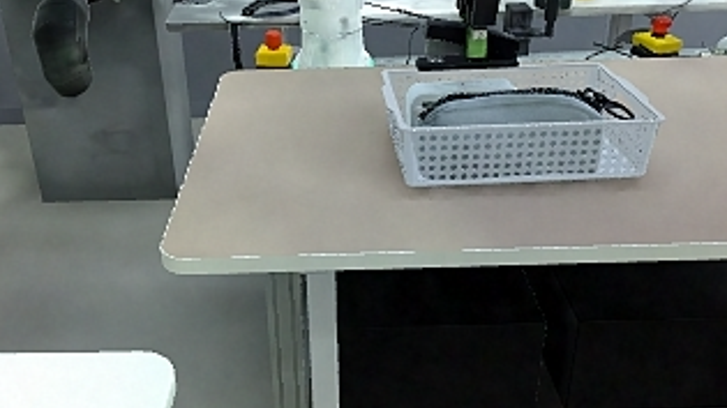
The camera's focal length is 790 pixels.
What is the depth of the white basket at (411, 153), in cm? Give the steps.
Real span ≈ 29.8 cm
Edges: (390, 128), (664, 118)
Apparent span = √((664 − 390)² + (128 − 118)²) = 274 px
Depth = focal length × real span / apparent span = 790 × 29.8 / 274 = 85.9 cm
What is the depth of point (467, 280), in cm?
161.8
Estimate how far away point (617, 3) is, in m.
1.816
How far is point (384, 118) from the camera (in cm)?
108.2
